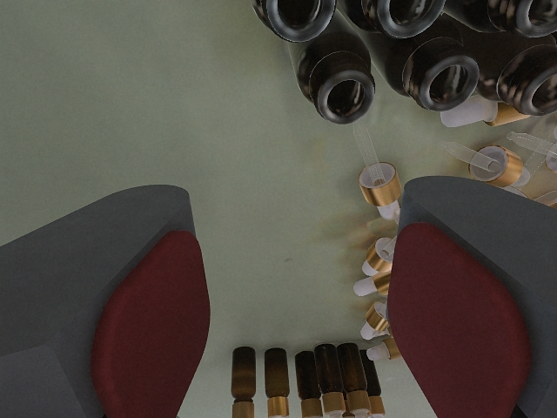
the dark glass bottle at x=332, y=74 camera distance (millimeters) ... 85
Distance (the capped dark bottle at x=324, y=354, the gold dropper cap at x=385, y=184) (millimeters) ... 225
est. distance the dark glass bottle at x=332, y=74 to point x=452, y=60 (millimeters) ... 30
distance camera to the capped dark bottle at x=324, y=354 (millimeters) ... 323
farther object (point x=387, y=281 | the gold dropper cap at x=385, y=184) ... point x=387, y=281
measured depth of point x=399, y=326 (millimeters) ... 68
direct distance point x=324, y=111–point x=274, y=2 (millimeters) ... 29
